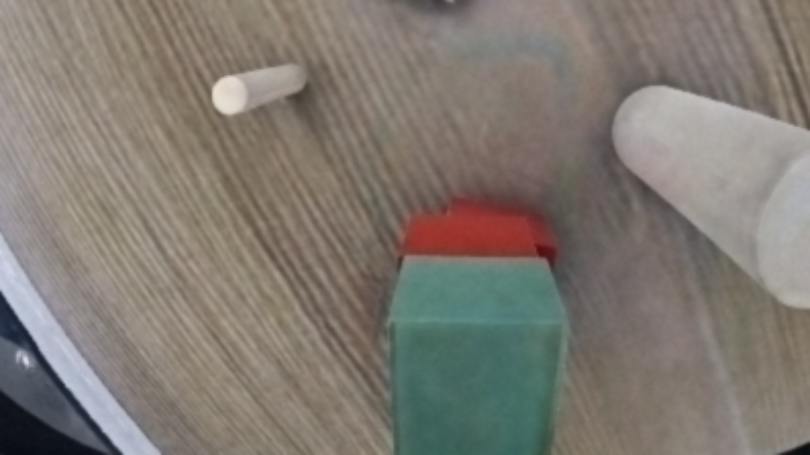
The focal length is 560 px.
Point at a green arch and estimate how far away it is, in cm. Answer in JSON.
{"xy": [476, 433], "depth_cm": 9.6}
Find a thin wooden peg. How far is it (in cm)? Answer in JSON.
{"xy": [225, 98], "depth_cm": 11.4}
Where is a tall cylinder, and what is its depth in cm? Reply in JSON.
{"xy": [790, 233], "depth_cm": 7.5}
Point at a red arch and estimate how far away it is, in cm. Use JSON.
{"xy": [425, 227], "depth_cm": 13.2}
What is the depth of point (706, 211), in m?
0.10
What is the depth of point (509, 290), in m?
0.10
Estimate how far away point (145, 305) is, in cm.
19.1
